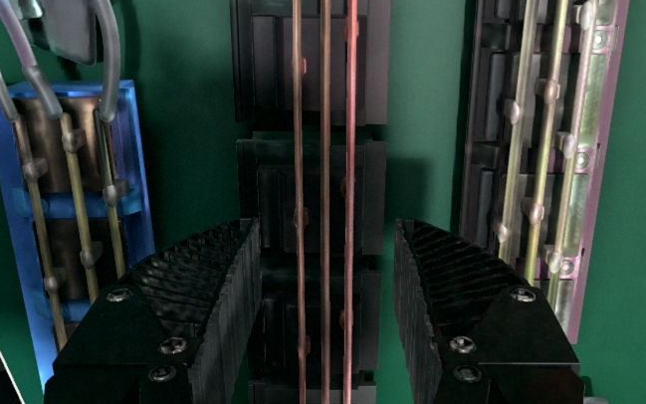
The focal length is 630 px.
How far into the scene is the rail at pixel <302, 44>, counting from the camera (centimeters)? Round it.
about 21 cm
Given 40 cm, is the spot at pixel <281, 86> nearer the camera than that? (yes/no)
yes
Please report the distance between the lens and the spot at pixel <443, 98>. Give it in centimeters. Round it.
about 24 cm
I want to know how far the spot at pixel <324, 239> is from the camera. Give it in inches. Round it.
about 9 in
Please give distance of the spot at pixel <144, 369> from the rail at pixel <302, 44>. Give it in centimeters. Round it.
about 13 cm
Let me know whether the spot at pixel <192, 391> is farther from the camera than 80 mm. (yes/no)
yes
